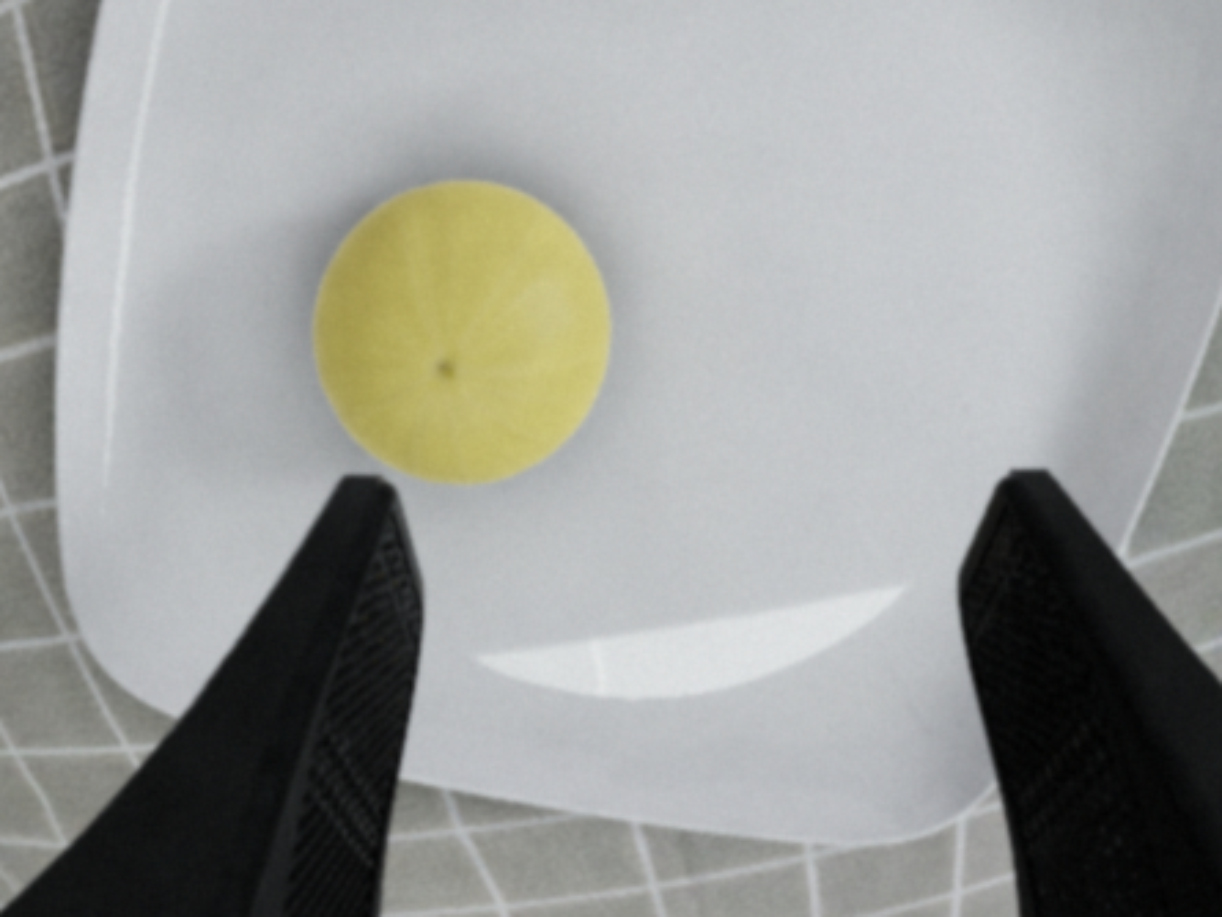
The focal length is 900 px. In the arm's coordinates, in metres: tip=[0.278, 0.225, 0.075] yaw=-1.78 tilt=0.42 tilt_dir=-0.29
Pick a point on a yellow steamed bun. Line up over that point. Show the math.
Yellow steamed bun: pixel (437, 295)
Spot straight below the gripper: (651, 335)
Error right in the image ≈ -0.036 m
Error up in the image ≈ 0.017 m
Image right, in the arm's axes = (cos(yaw), sin(yaw)) = (cos(-1.78), sin(-1.78)) = (-0.208, -0.978)
Image up, in the arm's axes = (-sin(yaw), cos(yaw)) = (0.978, -0.208)
Move = error right × image right + error up × image up = -0.036 × (-0.208, -0.978) + 0.017 × (0.978, -0.208) = (0.024, 0.032) m
Goal = tip + move = (0.278, 0.225) + (0.024, 0.032) = (0.302, 0.257) m
Distance to move = √(0.024² + 0.032²) = 0.040 m
Lined up already (within 0.02 m)? 0.040 ≥ 0.02, so no
